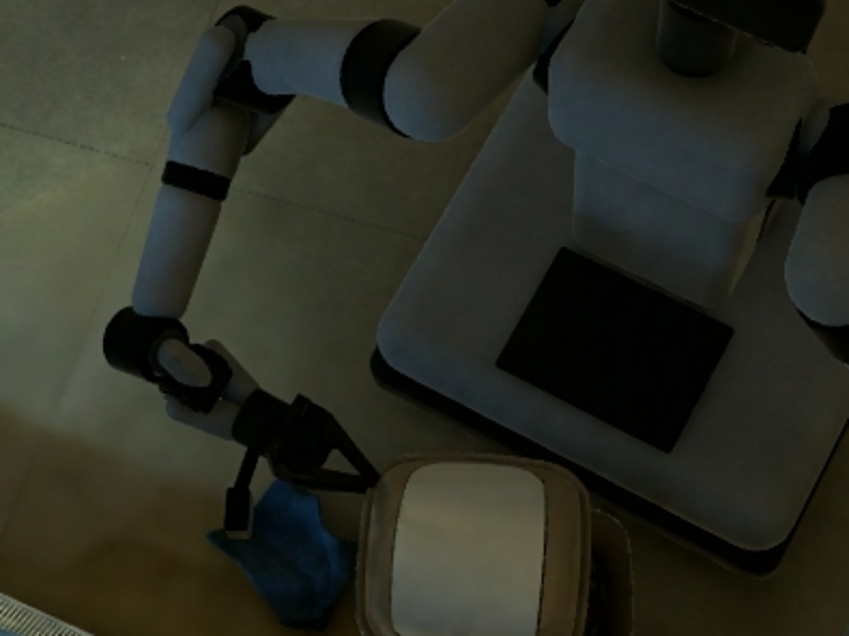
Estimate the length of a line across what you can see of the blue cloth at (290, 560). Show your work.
Real size ≈ 9.7 cm
Edges: (258, 588), (326, 530)
Size in pixels = √((326 - 258)² + (588 - 530)²) = 89 px
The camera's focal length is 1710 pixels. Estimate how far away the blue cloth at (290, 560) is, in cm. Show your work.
Distance from the camera = focal length × real size / size in pixels = 1710 × 9.7 / 89 = 186.4 cm
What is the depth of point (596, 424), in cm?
173.1
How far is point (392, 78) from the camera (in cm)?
135.5
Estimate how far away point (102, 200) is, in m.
2.082
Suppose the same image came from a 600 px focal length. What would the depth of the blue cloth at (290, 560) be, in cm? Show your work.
Distance from the camera = focal length × real size / size in pixels = 600 × 9.7 / 89 = 65.4 cm
